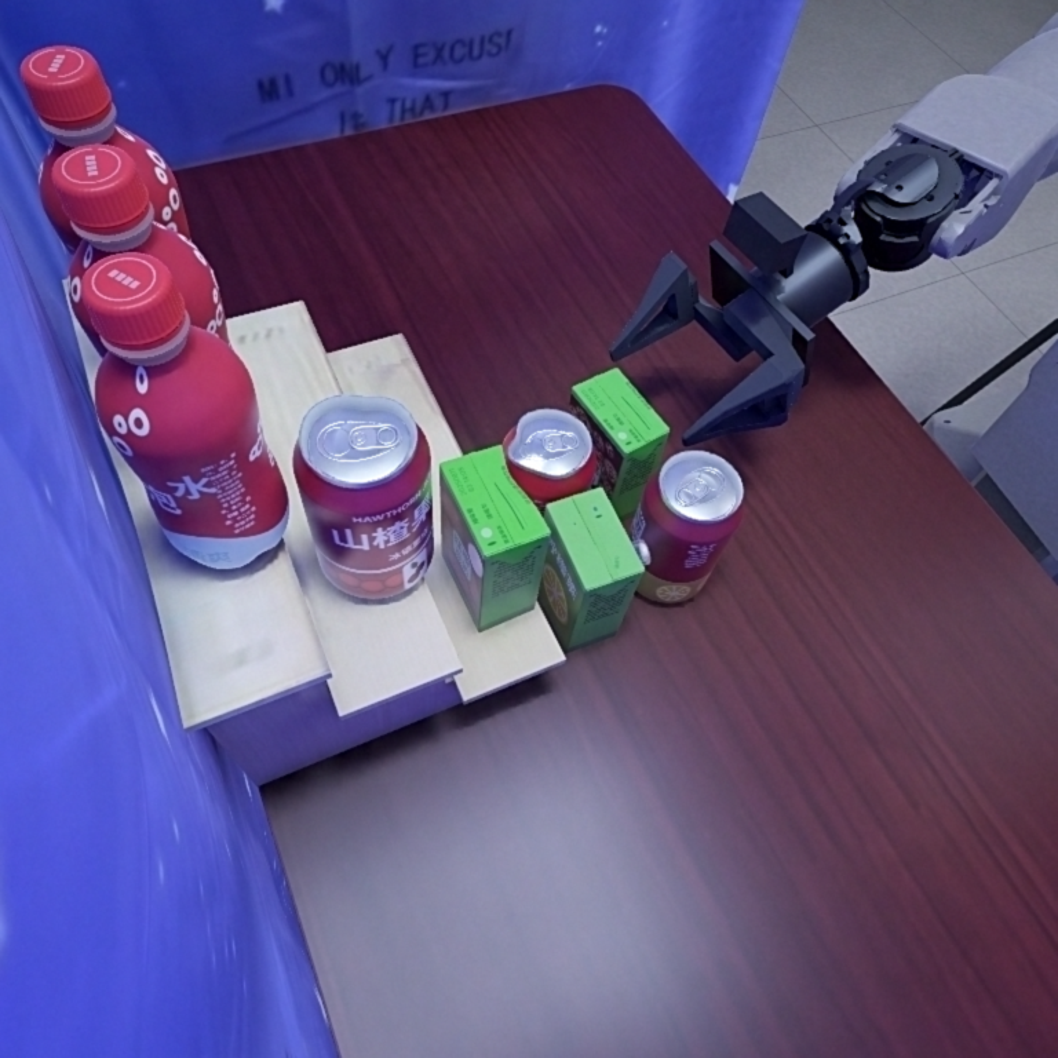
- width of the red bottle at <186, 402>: 5 cm
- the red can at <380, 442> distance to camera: 38 cm
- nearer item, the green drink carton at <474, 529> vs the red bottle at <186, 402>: the red bottle
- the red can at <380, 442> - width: 6 cm
